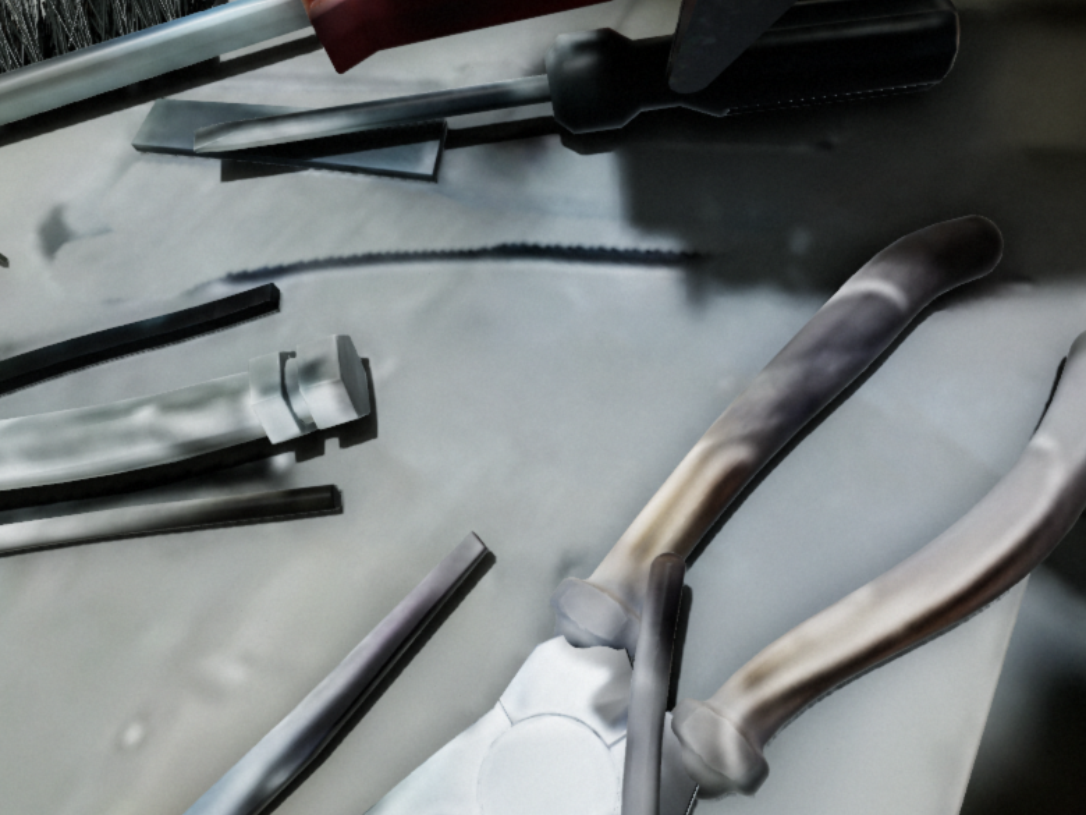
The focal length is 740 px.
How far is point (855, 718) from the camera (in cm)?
12.9
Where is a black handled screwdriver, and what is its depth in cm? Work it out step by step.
Position in the image: (890, 63)
Endpoints: (195, 130), (959, 33)
Span in the image = sqrt((959 - 195)^2 + (130 - 33)^2) = 770 px
Physical span: about 16.9 cm
Depth = focal length * physical span / span in the image = 740 * 16.9 / 770 = 16.2 cm
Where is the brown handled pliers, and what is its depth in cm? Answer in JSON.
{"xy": [557, 744], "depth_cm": 11.6}
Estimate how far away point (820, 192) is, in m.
0.169
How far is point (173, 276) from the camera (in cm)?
16.1
